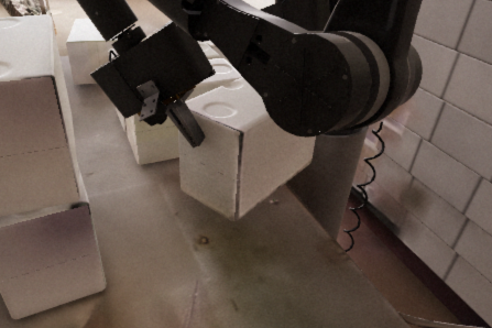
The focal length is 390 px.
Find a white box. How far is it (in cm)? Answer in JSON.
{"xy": [204, 183], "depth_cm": 58.6}
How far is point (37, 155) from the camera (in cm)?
39.8
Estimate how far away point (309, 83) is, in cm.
27.6
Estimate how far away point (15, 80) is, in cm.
35.4
